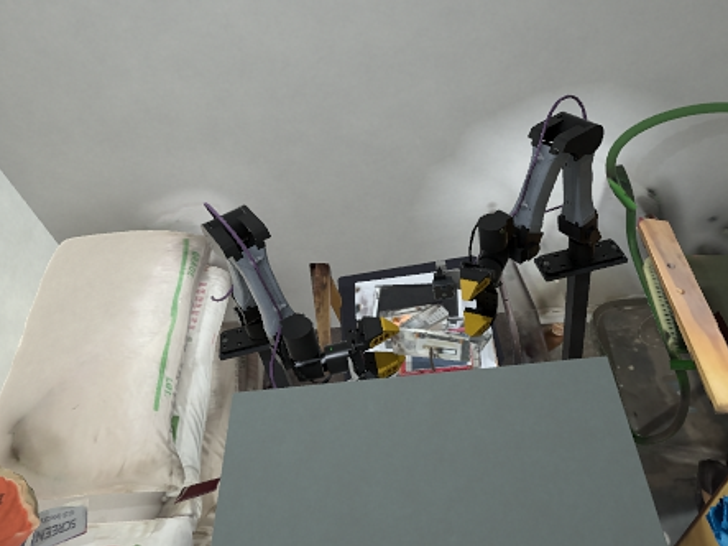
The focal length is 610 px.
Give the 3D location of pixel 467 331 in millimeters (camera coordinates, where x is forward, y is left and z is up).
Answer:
(1207, -204, -115)

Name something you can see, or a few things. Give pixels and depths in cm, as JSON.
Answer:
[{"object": "wooden beam", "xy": [709, 346], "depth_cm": 127.3}]

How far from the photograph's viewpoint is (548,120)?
1.185 metres

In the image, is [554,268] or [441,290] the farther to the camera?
[554,268]

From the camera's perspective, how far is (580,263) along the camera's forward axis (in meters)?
1.468

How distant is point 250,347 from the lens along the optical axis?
4.794 ft

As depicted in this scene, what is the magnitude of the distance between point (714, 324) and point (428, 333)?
67.0 centimetres

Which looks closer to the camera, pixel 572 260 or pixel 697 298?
pixel 697 298

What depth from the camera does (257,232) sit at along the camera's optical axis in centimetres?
112.2

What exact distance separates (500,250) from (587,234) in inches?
11.25

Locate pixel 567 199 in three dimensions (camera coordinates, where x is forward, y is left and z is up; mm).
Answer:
(1346, -454, 163)

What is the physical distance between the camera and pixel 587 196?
4.374 ft

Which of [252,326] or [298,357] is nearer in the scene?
[298,357]

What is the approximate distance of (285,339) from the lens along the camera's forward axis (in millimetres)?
1090

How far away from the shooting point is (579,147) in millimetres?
1189

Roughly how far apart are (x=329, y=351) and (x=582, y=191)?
651 millimetres

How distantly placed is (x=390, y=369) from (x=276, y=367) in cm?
44.8

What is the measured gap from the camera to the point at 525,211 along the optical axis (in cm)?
124.9
